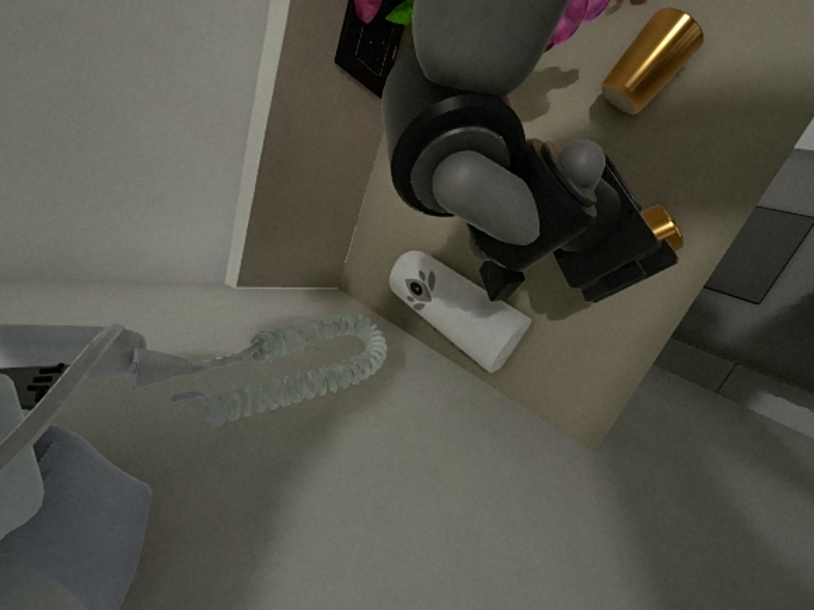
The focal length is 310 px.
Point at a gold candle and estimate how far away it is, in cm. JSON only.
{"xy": [674, 28], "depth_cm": 25.9}
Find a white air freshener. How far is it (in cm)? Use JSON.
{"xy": [488, 334], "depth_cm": 35.1}
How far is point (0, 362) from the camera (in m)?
0.11
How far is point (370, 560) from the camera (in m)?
0.17
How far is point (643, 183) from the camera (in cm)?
31.6
